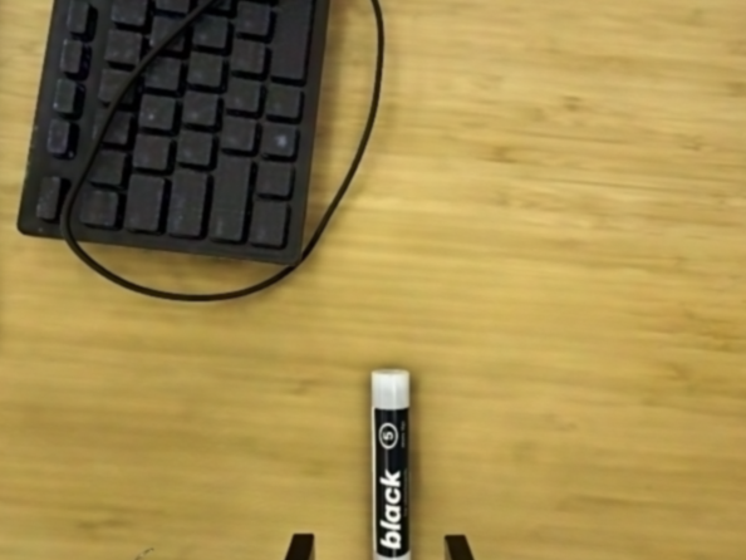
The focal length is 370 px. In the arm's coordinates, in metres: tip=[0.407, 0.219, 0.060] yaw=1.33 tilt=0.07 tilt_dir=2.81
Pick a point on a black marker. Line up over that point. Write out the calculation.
Black marker: at (397, 496)
Going straight down, the gripper lands at: (378, 501)
Error right in the image ≈ 0.009 m
Error up in the image ≈ 0.003 m
Image right, in the arm's axes = (cos(yaw), sin(yaw)) = (cos(1.33), sin(1.33)) = (0.238, 0.971)
Image up, in the arm's axes = (-sin(yaw), cos(yaw)) = (-0.971, 0.238)
Move = error right · image right + error up · image up = 0.009 · (0.238, 0.971) + 0.003 · (-0.971, 0.238) = (-0.001, 0.009) m
Target = tip + move = (0.407, 0.219) + (-0.001, 0.009) = (0.406, 0.228) m
Length of the move = √((-0.001)² + 0.009²) = 0.009 m
Lined up before moving (within 0.02 m)? 0.009 < 0.02, so yes
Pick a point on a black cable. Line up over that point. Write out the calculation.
Black cable: at (186, 20)
Going straight down, the gripper lands at: (378, 501)
Error right in the image ≈ -0.088 m
Error up in the image ≈ 0.221 m
Image right, in the arm's axes = (cos(yaw), sin(yaw)) = (cos(1.33), sin(1.33)) = (0.238, 0.971)
Image up, in the arm's axes = (-sin(yaw), cos(yaw)) = (-0.971, 0.238)
Move = error right · image right + error up · image up = -0.088 · (0.238, 0.971) + 0.221 · (-0.971, 0.238) = (-0.236, -0.033) m
Target = tip + move = (0.407, 0.219) + (-0.236, -0.033) = (0.171, 0.186) m
Length of the move = √((-0.236)² + (-0.033)²) = 0.238 m
Lined up before moving (within 0.02 m)? 0.238 ≥ 0.02, so no
